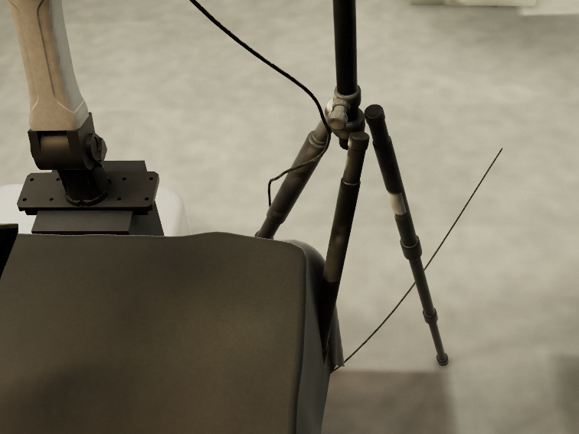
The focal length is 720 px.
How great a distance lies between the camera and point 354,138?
883 millimetres

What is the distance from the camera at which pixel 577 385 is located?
1630 mm

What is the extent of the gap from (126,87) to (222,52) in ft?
1.167

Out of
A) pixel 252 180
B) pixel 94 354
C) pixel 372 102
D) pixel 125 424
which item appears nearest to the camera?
pixel 125 424

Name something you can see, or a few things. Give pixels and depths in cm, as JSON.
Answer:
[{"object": "light stand", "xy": [348, 92], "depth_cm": 85.5}]

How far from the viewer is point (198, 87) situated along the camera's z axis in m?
2.376

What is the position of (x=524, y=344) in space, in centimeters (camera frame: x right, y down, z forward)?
(54.1, 29.5, 170.2)

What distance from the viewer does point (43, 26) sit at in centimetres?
83.7

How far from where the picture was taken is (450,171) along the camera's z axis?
6.816ft

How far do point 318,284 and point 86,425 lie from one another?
363mm

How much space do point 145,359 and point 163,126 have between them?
4.878 ft

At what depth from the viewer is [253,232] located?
77.04 inches

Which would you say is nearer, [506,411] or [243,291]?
[243,291]

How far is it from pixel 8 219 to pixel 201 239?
0.937 metres

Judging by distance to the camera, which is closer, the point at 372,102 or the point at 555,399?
the point at 555,399

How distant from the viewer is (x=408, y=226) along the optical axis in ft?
3.738

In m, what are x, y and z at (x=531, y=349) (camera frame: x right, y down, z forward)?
(0.555, 0.304, 1.693)

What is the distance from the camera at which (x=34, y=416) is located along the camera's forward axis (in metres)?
0.814
